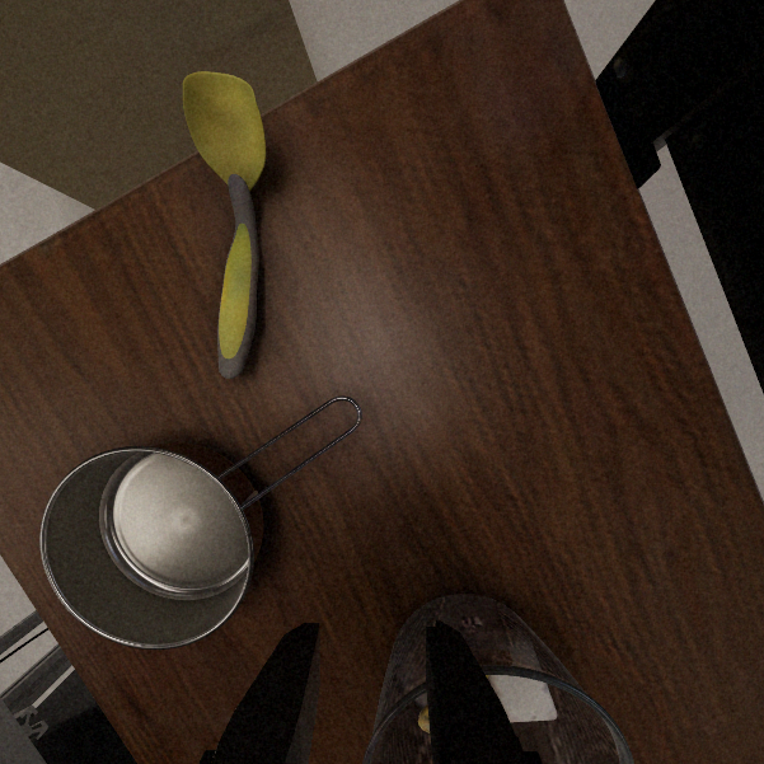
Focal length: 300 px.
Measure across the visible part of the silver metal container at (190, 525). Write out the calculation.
True span ≈ 8.5 cm
Opposite edges: (192, 444), (232, 616)
Span in the image = √((232 - 192)² + (616 - 444)²) = 177 px
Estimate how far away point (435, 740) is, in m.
0.080
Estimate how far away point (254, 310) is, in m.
0.151
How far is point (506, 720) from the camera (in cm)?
7.3
